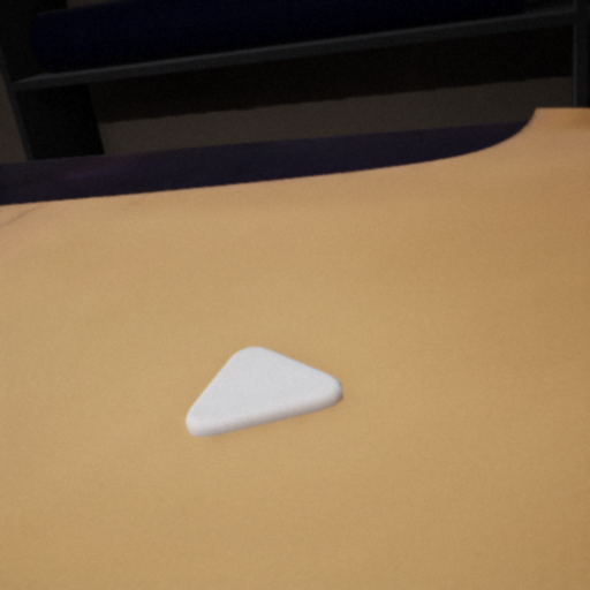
Distance, the spot at (266, 584) to the spot at (259, 483) in metres? Leave out the unit.
0.029

Distance, the spot at (246, 257) to the spot at (365, 180) in metres? Leave out the unit.
0.099

Distance, the spot at (388, 221) to the spot at (75, 242) in metres? Leave out the unit.
0.141

The spot at (75, 242) is how far from the camera in metres? Leave out the unit.
0.340

whether the spot at (388, 221) is farther from the viewer than the spot at (365, 180)
No

Along the viewing direction, how far away is the spot at (259, 483) in metres? Leave out the unit.
0.159

